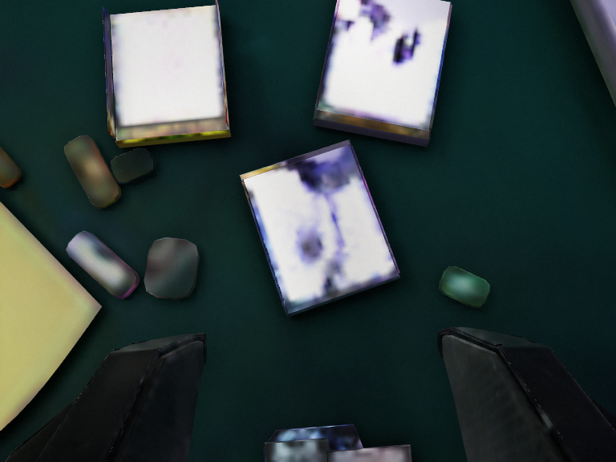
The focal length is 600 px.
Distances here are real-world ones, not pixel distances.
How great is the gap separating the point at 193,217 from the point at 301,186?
2.6cm

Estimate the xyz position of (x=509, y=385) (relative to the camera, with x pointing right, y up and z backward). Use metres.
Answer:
(0.024, -0.018, -0.070)

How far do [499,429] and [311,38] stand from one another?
10.6 centimetres

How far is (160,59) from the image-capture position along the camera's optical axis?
14.1cm

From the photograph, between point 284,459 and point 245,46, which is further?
point 245,46

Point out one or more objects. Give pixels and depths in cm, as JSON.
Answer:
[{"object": "flat rectangular block", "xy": [307, 229], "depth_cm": 13.3}, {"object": "battery", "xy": [171, 53], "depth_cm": 14.1}]

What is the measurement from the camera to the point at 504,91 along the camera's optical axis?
145 millimetres

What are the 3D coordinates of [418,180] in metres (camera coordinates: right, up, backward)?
(0.026, 0.012, -0.141)

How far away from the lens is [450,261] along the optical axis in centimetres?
13.7

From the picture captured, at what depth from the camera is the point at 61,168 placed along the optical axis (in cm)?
14.1

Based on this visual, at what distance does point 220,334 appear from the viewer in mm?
134

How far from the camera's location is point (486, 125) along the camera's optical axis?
0.470 ft

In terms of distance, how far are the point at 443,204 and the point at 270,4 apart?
66 millimetres

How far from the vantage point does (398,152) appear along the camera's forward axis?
5.59 inches

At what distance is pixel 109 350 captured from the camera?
133 mm

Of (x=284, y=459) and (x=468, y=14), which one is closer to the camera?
(x=284, y=459)
